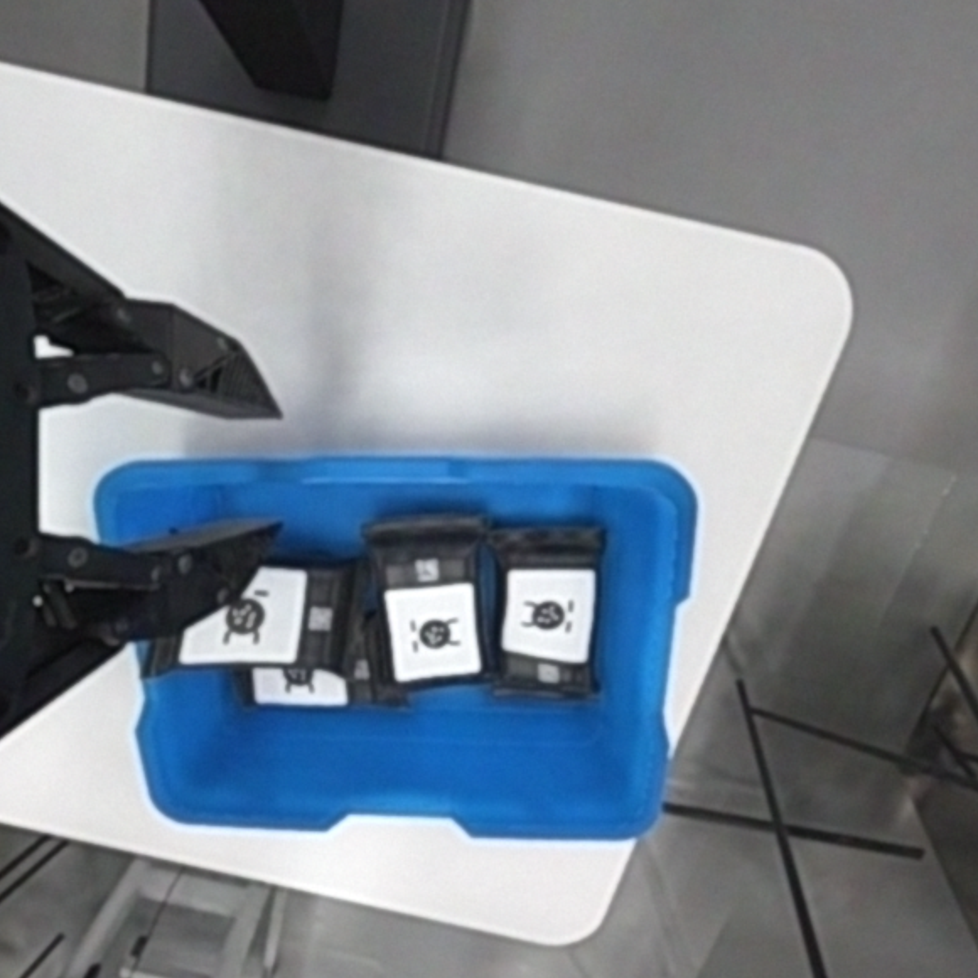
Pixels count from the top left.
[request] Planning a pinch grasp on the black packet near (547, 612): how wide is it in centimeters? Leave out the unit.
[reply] 6.9
